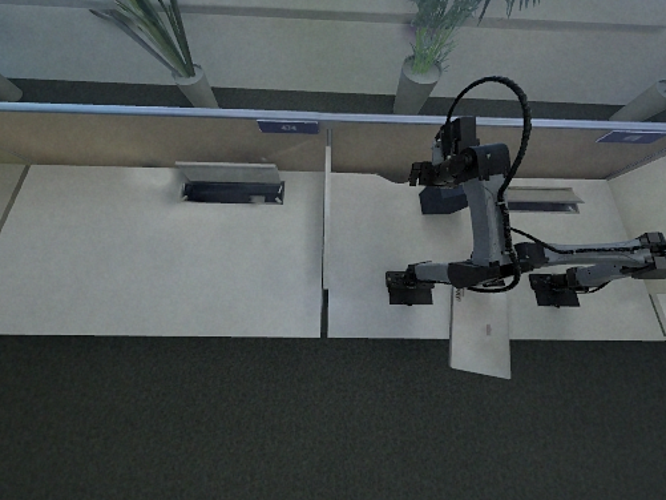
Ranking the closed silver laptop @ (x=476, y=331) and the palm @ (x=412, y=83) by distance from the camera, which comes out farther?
the palm
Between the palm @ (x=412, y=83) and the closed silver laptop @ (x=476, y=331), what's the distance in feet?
6.2 ft
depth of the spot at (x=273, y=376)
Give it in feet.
4.6 ft
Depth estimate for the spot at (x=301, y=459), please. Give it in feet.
4.2 ft
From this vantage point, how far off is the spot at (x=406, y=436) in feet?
4.4 ft
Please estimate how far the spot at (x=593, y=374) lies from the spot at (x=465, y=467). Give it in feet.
3.8 ft
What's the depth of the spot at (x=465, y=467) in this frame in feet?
4.3 ft
